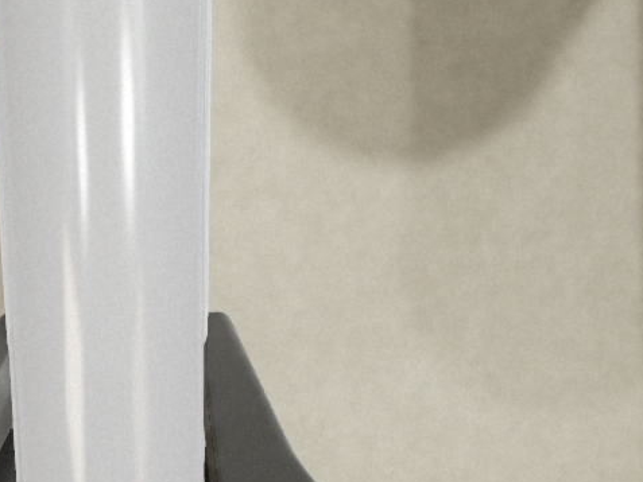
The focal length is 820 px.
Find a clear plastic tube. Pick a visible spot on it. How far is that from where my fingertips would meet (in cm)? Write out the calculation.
Where the fingertips would meet: pixel (118, 343), depth: about 11.2 cm
Clear plastic tube: pixel (123, 72), depth: about 8.3 cm
Ahead = object depth - fingertip depth = 8.3 - 11.2 = -2.9 cm
Right of the fingertips: about 0.3 cm
Down from the fingertips: about -3.0 cm
Distance = sqrt(ahead^2 + right^2 + down^2) = sqrt((-2.9)^2 + 0.3^2 + (-3.0)^2) = 4.2 cm
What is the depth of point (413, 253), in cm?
18.5
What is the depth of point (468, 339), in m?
0.189
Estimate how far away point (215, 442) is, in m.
0.079
